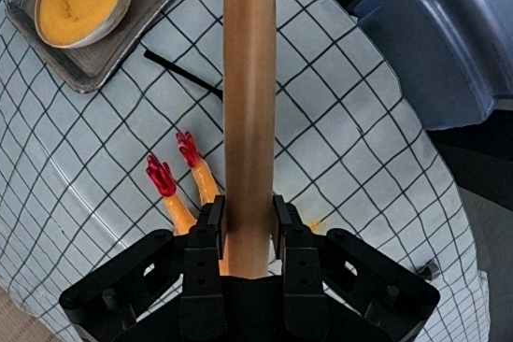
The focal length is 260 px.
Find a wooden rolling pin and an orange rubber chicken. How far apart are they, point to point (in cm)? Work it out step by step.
Wooden rolling pin: at (252, 97), depth ≈ 11.6 cm
Orange rubber chicken: at (164, 177), depth ≈ 18.6 cm
Gap in the image plane ≈ 7.5 cm
Depth gap = 18.6 - 11.6 = 7.0 cm
Total distance = √(gap in the image plane² + depth gap²) = √(7.5² + 7.0²) = 10.3 cm
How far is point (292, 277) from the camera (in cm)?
7.4
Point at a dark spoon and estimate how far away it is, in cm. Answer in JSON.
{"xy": [149, 54], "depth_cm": 23.3}
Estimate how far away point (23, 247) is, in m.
0.294
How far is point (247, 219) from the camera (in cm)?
13.5
